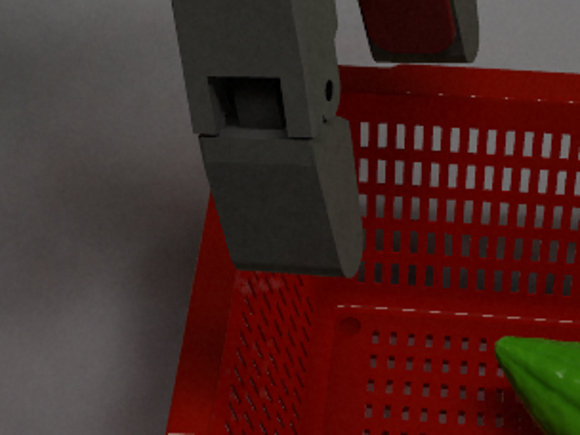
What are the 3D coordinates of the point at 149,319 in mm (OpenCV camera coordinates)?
(-59, 43, 684)

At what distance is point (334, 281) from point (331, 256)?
22.1 centimetres

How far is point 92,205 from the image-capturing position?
0.725m

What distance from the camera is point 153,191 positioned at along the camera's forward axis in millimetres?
728

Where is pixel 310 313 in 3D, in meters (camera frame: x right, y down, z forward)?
(0.008, 0.039, 0.661)

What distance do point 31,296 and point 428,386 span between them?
0.571 ft

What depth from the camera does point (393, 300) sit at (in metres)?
0.676

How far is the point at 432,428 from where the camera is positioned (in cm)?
64.0

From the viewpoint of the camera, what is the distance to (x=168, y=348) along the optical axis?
675 mm

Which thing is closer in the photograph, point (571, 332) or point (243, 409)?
point (243, 409)

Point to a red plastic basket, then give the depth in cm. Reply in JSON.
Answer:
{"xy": [298, 310], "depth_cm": 64.3}

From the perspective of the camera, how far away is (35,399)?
661 millimetres

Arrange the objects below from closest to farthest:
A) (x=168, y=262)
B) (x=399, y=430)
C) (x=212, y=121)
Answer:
(x=212, y=121) → (x=399, y=430) → (x=168, y=262)

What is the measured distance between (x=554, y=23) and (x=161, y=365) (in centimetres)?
26.5

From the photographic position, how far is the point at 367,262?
2.187 ft

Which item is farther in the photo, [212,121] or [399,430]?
[399,430]

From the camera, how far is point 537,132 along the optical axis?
0.616 meters

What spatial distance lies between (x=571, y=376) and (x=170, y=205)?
21.1 cm
